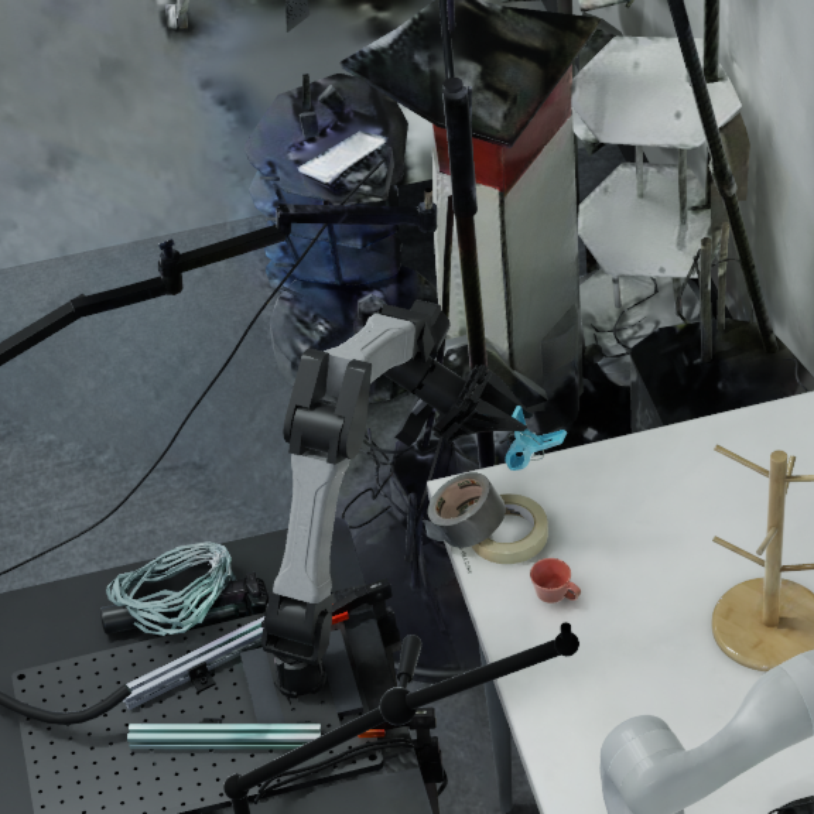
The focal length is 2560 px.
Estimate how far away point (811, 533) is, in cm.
368.9
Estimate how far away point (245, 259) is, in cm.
527.0
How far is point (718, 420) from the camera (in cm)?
385.7
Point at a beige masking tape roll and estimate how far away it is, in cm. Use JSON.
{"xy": [493, 554], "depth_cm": 366.7}
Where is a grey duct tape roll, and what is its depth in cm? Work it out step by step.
Pixel: (461, 493)
Edges: (429, 536), (495, 489)
Size in the image = sqrt((495 - 429)^2 + (536 - 489)^2) = 81 px
True size: about 11.9 cm
Distance = focal length * true size / size in the image = 2560 * 11.9 / 81 = 376.1 cm
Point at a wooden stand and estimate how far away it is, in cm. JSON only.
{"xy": [746, 626], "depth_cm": 355.5}
